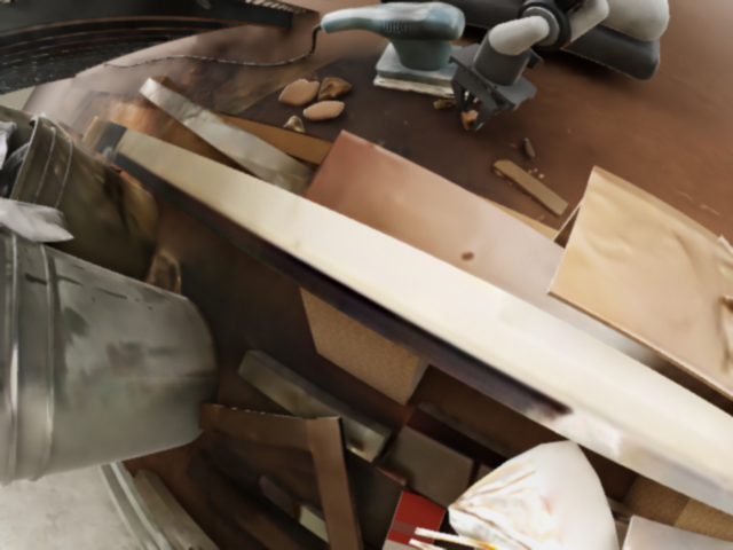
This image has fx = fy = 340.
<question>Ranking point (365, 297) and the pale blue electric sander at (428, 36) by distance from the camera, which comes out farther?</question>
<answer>the pale blue electric sander at (428, 36)</answer>
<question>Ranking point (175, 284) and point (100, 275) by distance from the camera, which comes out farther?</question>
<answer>point (175, 284)</answer>
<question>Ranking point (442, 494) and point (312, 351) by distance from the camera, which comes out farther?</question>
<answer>point (312, 351)</answer>
